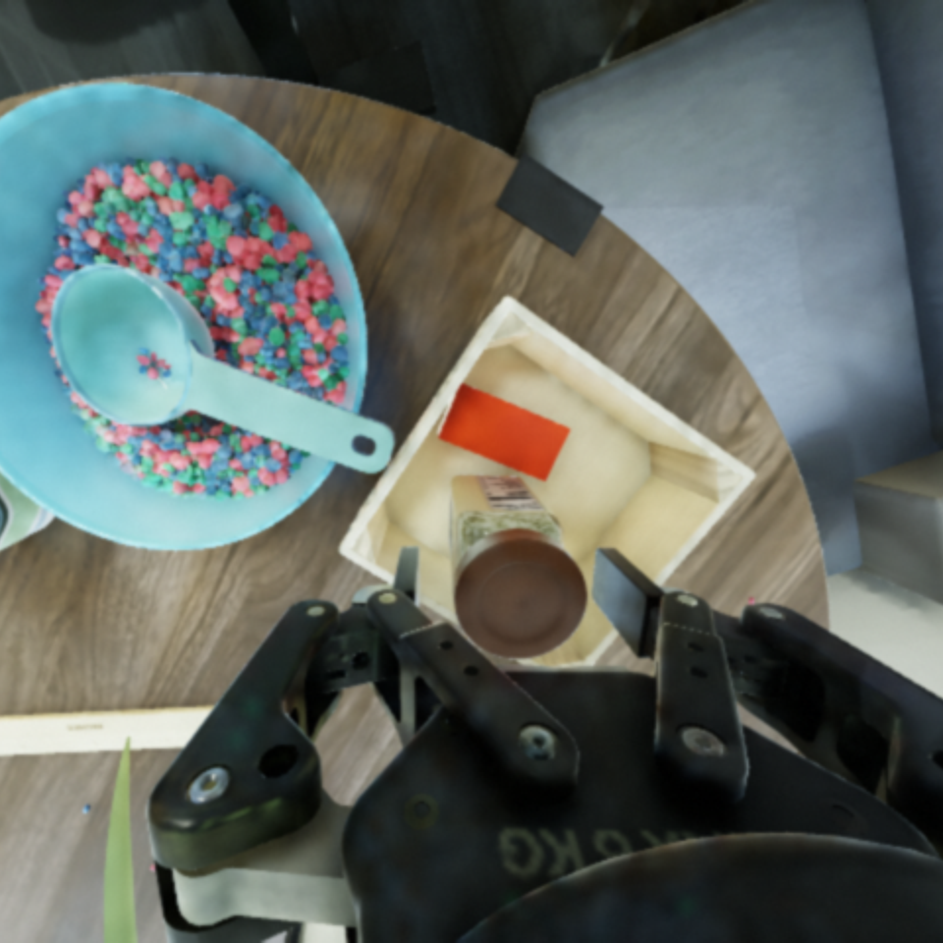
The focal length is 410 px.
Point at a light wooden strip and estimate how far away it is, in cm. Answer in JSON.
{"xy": [67, 729], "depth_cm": 27.6}
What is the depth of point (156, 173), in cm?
16.8
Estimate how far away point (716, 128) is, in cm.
72.7
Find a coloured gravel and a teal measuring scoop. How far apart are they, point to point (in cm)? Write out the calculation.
Coloured gravel: pixel (211, 277), depth ~ 17.9 cm
Teal measuring scoop: pixel (169, 366), depth ~ 19.0 cm
Difference across the image ~ 4.4 cm
Depth difference = 19.0 - 17.9 = 1.1 cm
Total distance = sqrt(difference across the image**2 + depth difference**2) = sqrt(4.4**2 + 1.1**2) = 4.5 cm
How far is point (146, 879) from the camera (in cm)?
30.8
